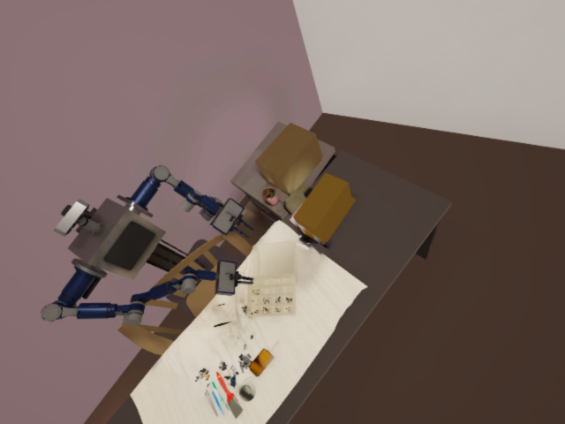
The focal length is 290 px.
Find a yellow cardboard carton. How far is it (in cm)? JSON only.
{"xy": [330, 210], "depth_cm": 134.6}
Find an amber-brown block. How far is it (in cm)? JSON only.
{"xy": [261, 359], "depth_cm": 130.4}
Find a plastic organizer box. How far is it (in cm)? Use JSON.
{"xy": [276, 275], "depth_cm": 143.2}
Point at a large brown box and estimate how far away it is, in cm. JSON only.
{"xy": [293, 151], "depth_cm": 156.5}
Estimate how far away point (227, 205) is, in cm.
132.0
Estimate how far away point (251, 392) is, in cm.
127.7
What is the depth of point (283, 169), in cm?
153.0
